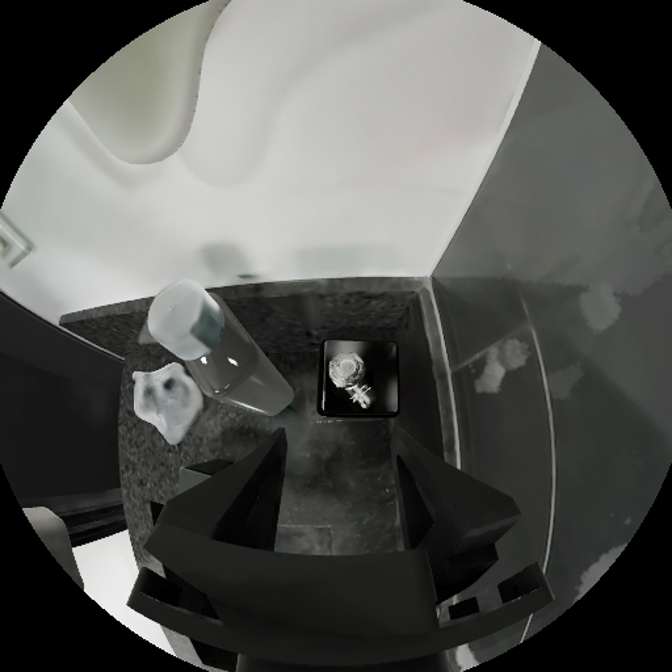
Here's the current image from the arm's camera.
How far into the scene is the point at (217, 494), counting from the camera? Round it. Answer: 0.06 metres
farther from camera: the point at (255, 554) than the mouthwash bottle near (257, 377)? Write 1 for yes and 0 for no. Answer: 0
The point at (229, 473) or the point at (383, 358), farther from camera? Answer: the point at (383, 358)
Which one is closer up, the point at (274, 452) or the point at (444, 488)? Answer: the point at (444, 488)
I'm wondering how far the mouthwash bottle near (257, 377) is from the point at (364, 398). Round it. Answer: 0.08 metres
quick q: the point at (364, 398) under 0.4 metres from the cam? Write 1 for yes and 0 for no. Answer: 1
